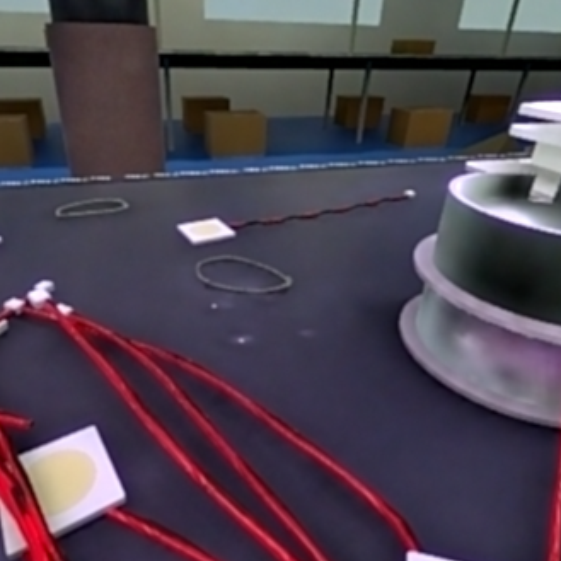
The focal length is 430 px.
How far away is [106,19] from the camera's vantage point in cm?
54.9

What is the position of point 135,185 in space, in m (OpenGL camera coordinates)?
(-0.084, 0.055, -0.238)

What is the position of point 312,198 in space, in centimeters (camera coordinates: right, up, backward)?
(1.5, 4.4, -23.3)

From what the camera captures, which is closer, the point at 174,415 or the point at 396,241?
the point at 174,415

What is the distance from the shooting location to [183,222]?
0.193 m

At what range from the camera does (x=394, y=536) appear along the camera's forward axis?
75 millimetres

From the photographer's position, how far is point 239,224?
187mm

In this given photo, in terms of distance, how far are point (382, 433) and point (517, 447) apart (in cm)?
2.7

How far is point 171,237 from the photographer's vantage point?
0.580 feet

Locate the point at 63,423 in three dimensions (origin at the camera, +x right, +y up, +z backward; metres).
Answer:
(-0.047, -0.031, -0.088)

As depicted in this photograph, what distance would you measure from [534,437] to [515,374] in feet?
0.043

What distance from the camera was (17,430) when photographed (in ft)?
0.281

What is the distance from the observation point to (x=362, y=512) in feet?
0.256

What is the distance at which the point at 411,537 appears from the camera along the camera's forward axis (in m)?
0.071

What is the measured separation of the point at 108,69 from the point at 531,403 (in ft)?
2.082

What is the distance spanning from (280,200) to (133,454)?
0.165 m

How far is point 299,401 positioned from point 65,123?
0.662m

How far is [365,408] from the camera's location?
10.0 centimetres
